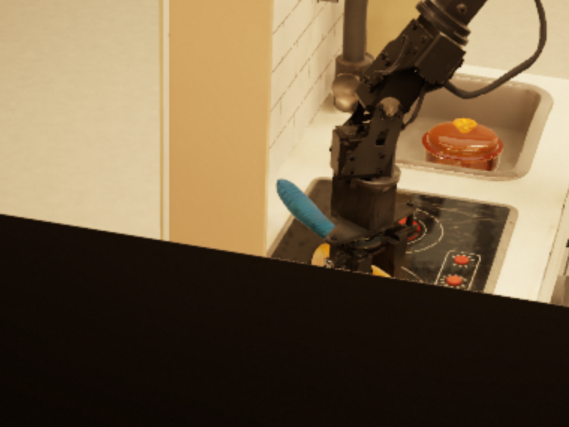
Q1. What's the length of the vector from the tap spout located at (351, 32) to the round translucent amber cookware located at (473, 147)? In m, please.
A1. around 0.17 meters

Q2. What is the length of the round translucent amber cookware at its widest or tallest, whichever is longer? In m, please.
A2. around 0.08 meters

